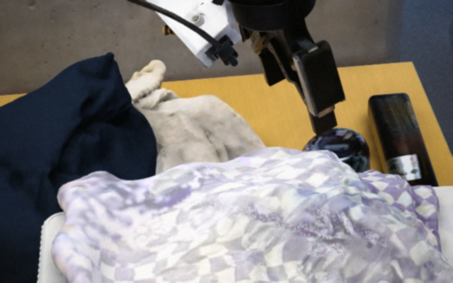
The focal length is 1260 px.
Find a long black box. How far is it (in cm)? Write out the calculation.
Position in the image: (405, 152)
Opposite edges: (377, 150), (421, 135)
Span in the image = √((421 - 377)² + (150 - 135)²) = 46 px
Real span ≈ 4.6 cm
Distance = focal length · real span / span in the image = 1260 · 4.6 / 46 = 126.0 cm
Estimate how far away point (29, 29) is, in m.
1.347
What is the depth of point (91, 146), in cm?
113.0
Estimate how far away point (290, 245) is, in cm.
92.1
